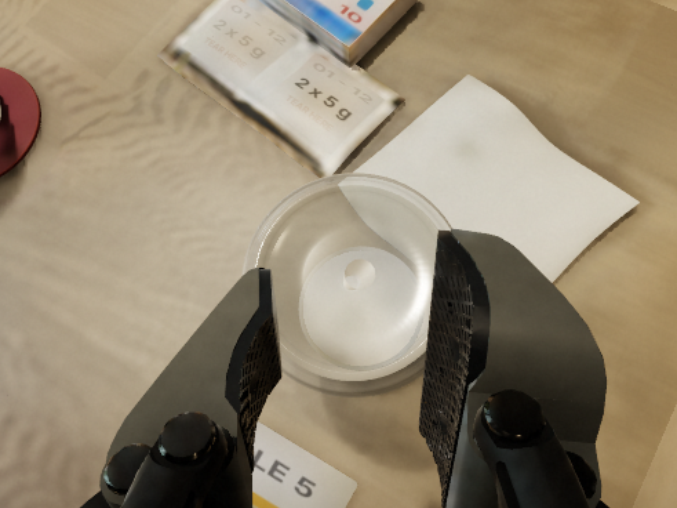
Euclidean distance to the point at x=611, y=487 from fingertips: 248 mm
